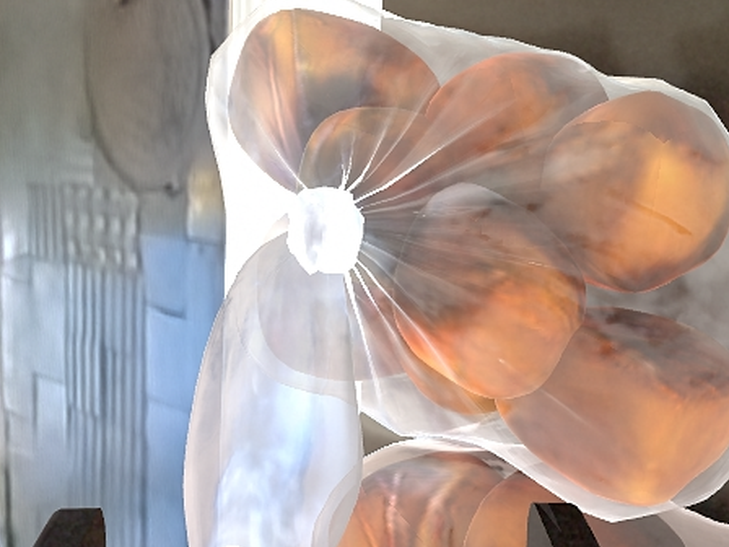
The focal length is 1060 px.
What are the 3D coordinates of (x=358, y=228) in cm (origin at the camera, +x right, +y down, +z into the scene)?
(-0.1, -1.1, 25.1)

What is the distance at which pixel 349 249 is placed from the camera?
25.1 cm

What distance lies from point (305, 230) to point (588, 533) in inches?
5.06

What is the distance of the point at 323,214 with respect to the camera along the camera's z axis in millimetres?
247

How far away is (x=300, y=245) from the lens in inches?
9.90

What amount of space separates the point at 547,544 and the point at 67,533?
6.2 cm

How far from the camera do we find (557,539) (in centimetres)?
13.4

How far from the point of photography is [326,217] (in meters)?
0.25

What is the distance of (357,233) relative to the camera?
0.821 ft

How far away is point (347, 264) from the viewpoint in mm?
253

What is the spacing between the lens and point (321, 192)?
9.92 inches

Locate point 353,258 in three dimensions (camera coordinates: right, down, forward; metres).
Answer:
(-0.003, -0.004, 0.252)

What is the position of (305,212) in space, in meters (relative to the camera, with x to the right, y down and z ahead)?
(-0.014, -0.014, 0.249)

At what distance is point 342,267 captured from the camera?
0.25 meters
